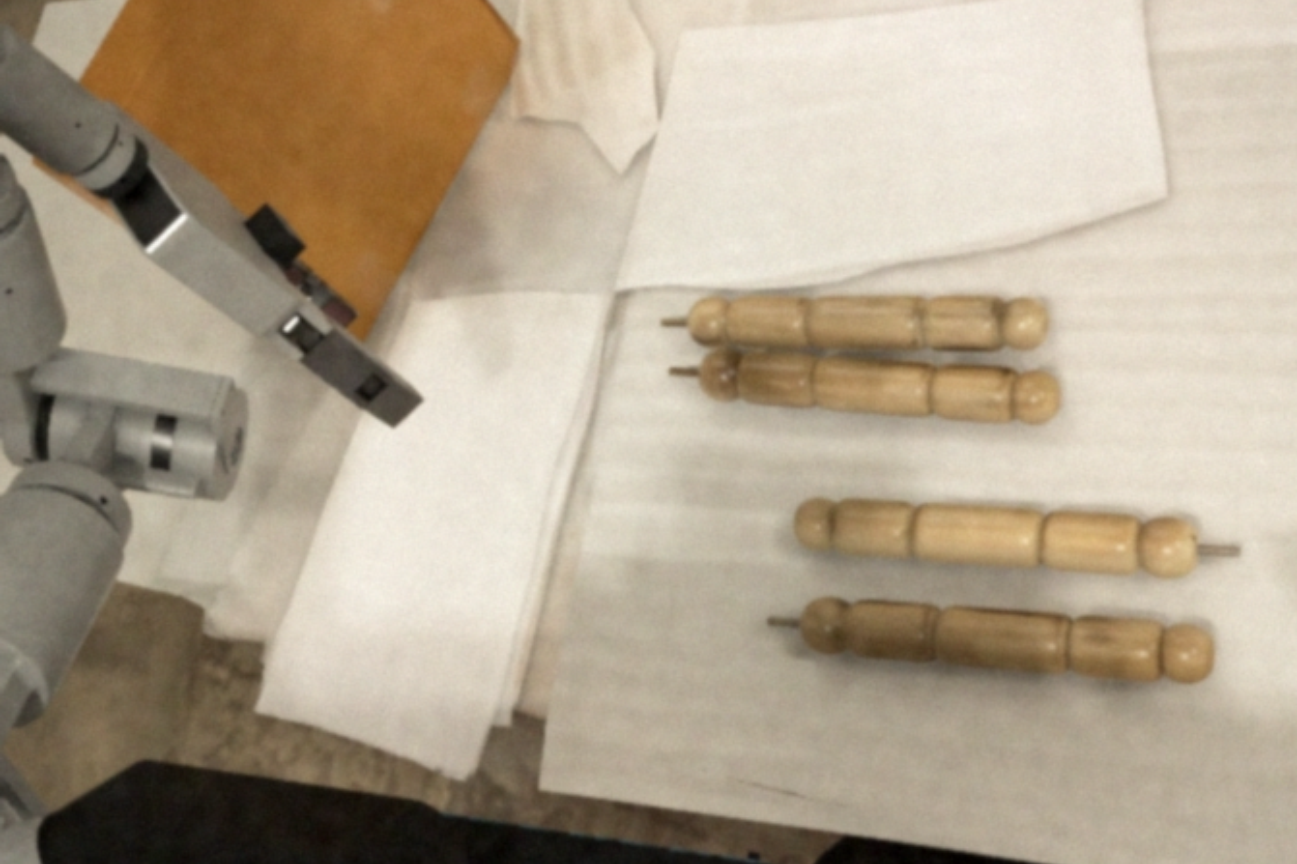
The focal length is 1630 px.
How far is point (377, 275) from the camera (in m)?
1.63
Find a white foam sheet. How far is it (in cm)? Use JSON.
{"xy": [795, 140], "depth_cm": 151.4}
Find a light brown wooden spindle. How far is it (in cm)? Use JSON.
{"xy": [1145, 547], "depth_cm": 122.2}
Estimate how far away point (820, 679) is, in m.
1.33
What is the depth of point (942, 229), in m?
1.42
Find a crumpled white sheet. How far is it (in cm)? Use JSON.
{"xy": [582, 37], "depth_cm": 164.0}
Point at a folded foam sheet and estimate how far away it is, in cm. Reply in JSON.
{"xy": [389, 590], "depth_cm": 151.5}
